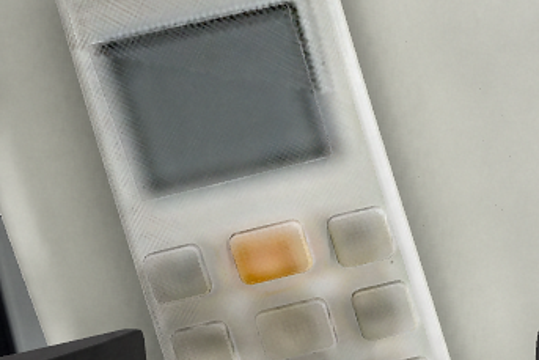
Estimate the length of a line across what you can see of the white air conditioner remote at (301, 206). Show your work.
Actual size: about 4.2 cm
Endpoints: (133, 258), (394, 179)
Size in pixels = sqrt((394 - 133)^2 + (258 - 179)^2) = 273 px
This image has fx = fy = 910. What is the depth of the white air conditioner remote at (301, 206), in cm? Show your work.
Distance = focal length * actual size / size in pixels = 910 * 4.2 / 273 = 14.0 cm
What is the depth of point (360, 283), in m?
0.143
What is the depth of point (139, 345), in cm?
11.9
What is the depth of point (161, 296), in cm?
14.1
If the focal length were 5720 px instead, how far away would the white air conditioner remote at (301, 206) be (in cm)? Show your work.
Distance = focal length * actual size / size in pixels = 5720 * 4.2 / 273 = 88.0 cm
